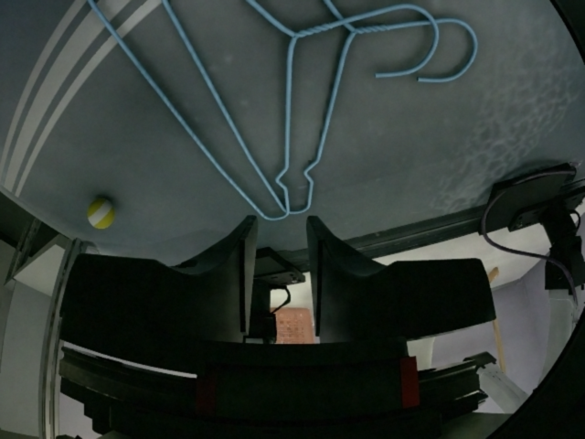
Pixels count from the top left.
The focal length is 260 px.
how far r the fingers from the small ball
From the fingertips, the distance to the small ball comes to 0.274 metres.

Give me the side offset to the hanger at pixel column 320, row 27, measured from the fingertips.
The left/right displacement of the hanger at pixel column 320, row 27 relative to the tool tip is 0.025 metres right.

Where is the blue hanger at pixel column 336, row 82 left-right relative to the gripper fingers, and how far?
Centering the tool tip on the blue hanger at pixel column 336, row 82 calls for a sideways translation of 0.041 metres right.

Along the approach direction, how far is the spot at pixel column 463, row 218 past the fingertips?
The approach depth from the fingertips to the spot at pixel column 463, row 218 is about 0.106 metres.

